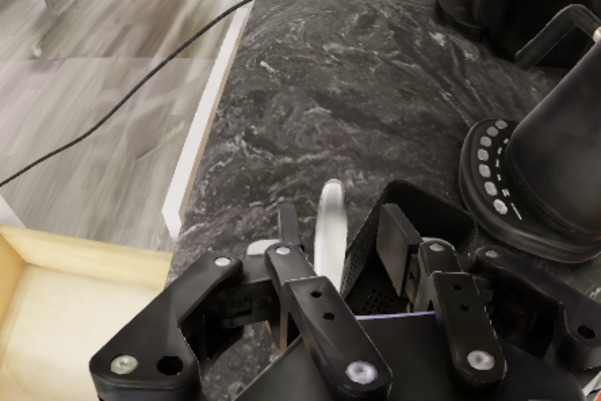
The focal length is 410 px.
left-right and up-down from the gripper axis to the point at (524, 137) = Right by 203 millimeters; up by 8 millimeters.
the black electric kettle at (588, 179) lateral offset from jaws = Right by 227 millimeters.
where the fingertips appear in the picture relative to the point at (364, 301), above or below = Above.
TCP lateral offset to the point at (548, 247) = Right by 220 millimeters.
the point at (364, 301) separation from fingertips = 151 millimeters.
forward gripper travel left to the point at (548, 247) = 109 millimeters.
